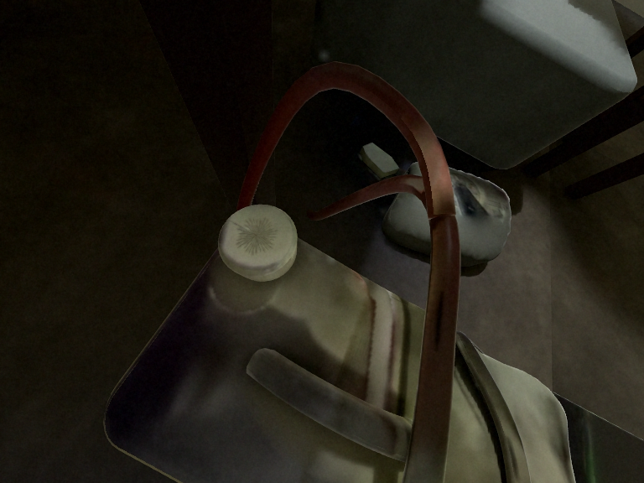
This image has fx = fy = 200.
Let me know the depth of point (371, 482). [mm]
107 mm
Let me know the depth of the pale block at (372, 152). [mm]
494 mm
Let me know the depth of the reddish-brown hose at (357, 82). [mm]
126 mm
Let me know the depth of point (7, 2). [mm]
445 mm
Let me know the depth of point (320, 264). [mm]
139 mm
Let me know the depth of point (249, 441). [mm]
101 mm
